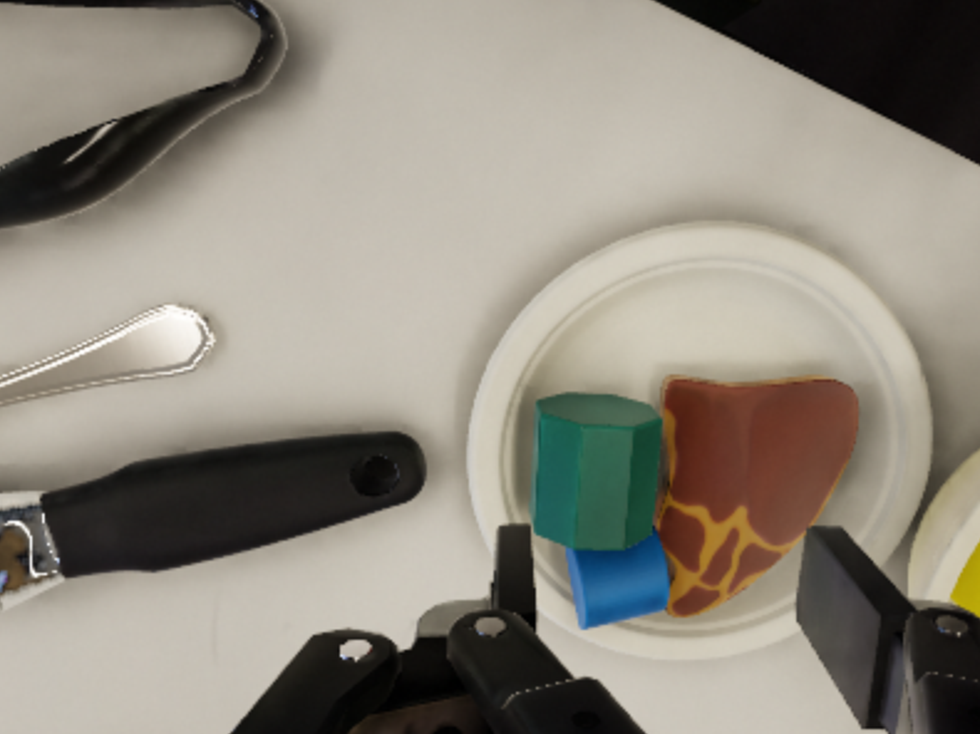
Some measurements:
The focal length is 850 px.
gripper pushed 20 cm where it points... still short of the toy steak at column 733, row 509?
no
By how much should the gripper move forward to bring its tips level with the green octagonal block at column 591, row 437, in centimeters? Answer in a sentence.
The forward distance from the fingertips along the gripper's axis to the green octagonal block at column 591, row 437 is 7.6 cm.
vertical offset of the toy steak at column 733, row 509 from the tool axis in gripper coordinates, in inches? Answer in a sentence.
The gripper's vertical error to the toy steak at column 733, row 509, expressed in its own frame, is 1.3 in down.
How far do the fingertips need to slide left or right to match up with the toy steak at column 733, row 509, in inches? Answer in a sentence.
The left/right displacement of the toy steak at column 733, row 509 relative to the tool tip is 1.7 in right.
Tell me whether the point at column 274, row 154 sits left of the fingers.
yes
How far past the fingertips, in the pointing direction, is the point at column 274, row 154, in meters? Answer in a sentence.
Along the gripper's pointing direction, the point at column 274, row 154 lies ahead of the fingertips by 0.115 m.
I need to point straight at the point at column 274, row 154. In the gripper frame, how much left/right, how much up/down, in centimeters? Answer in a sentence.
The alignment correction needed for the point at column 274, row 154 in the end effector's frame is 10.0 cm left and 7.9 cm up.
